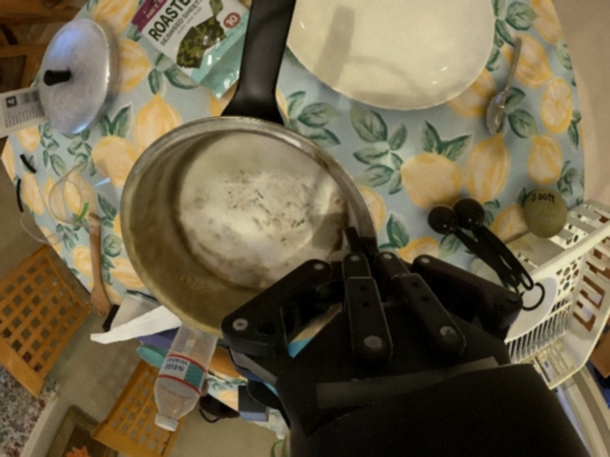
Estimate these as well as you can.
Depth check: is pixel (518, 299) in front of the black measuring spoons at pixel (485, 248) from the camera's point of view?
yep
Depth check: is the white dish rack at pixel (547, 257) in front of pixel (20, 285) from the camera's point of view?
yep
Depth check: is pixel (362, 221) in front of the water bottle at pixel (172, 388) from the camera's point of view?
yep
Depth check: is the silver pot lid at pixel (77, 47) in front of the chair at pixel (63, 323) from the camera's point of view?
yep
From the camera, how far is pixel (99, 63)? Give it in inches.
7.6 inches
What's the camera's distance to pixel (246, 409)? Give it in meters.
0.463 meters
